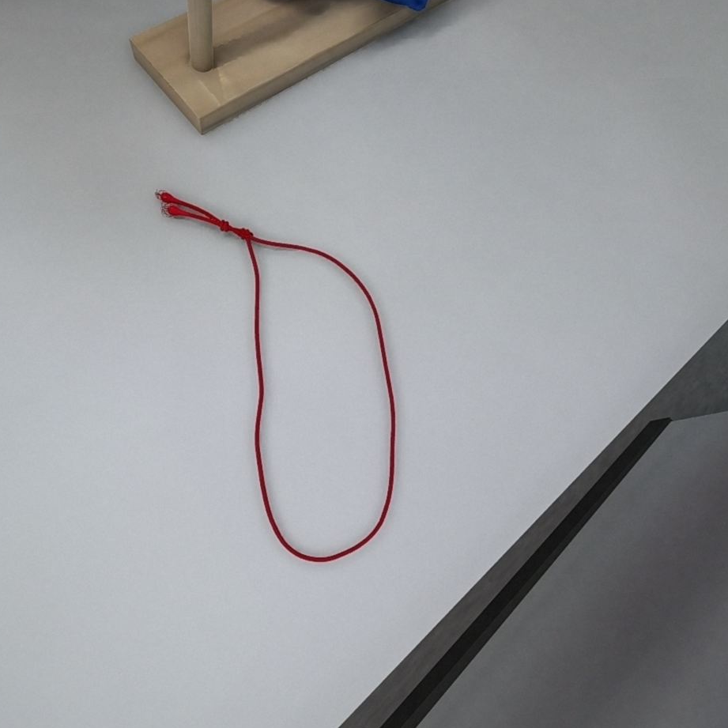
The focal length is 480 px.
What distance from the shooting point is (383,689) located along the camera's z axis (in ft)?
3.051

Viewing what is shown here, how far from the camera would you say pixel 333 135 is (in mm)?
374

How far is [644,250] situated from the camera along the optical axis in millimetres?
410

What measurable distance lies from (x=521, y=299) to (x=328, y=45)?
0.808 ft

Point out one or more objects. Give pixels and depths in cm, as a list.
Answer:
- red cord (170,210): 32.1 cm

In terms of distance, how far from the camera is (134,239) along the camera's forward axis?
0.318m

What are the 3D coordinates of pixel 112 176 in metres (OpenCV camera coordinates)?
(-0.172, -0.128, 0.326)

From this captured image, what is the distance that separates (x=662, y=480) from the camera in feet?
3.230

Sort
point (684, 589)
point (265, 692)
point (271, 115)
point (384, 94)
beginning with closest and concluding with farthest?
point (265, 692)
point (271, 115)
point (384, 94)
point (684, 589)

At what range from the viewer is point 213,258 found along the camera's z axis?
0.326 metres

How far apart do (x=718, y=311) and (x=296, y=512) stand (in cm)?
38.7

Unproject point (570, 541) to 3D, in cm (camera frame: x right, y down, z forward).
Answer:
(44.9, 38.8, 103.4)

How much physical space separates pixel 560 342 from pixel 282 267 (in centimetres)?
21.6

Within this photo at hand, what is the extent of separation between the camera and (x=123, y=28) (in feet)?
1.179

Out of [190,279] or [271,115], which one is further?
[271,115]

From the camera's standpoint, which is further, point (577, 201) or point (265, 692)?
point (577, 201)

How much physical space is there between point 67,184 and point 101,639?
0.930ft

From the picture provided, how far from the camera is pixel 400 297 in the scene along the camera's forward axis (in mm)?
349
